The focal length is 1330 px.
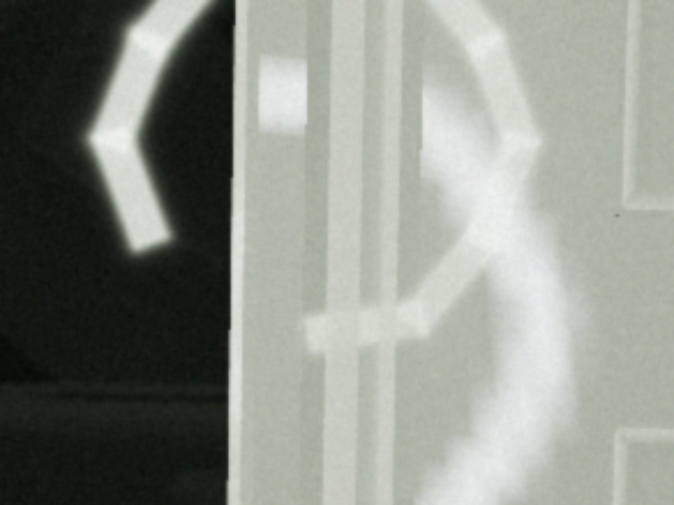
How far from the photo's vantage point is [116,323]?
13.3cm

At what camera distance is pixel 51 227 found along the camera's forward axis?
5.23 inches

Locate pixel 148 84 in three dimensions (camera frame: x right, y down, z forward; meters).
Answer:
(-0.019, -0.017, 0.133)

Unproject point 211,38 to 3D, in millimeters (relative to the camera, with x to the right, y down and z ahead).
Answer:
(-12, -21, 132)

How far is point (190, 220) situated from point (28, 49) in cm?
2.3

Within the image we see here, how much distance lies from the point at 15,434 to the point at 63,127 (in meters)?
0.031

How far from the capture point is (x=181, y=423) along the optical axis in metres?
0.133

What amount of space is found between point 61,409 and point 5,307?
0.012 metres

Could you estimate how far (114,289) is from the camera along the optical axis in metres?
0.133

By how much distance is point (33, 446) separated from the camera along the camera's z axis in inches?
5.24

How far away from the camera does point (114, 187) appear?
133mm

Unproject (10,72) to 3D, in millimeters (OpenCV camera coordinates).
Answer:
(-32, -18, 133)

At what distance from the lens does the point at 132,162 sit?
0.133 m

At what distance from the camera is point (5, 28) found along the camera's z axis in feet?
0.436

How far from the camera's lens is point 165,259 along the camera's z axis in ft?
0.435
